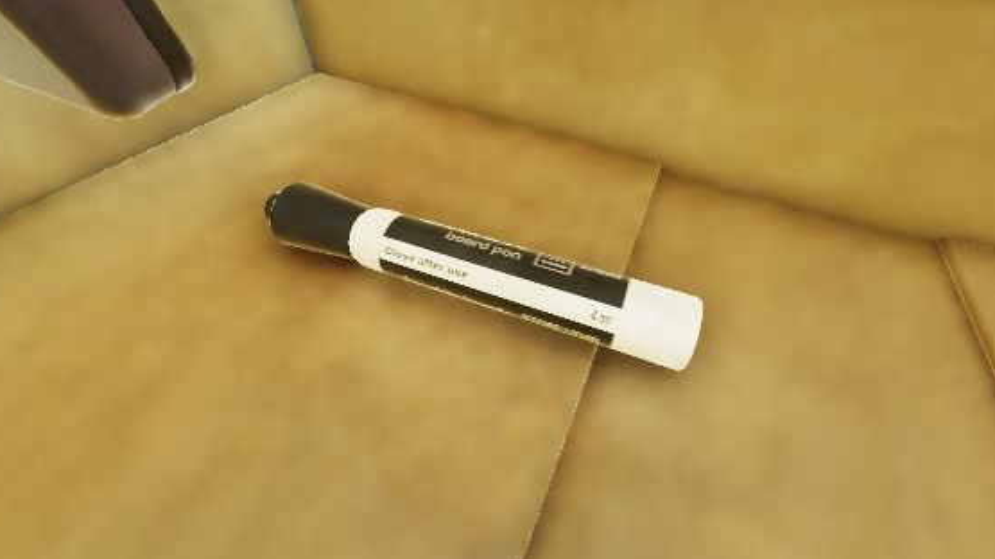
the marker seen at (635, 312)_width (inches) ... 0.7
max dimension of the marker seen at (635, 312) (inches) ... 3.5
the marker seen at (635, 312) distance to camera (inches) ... 3.8
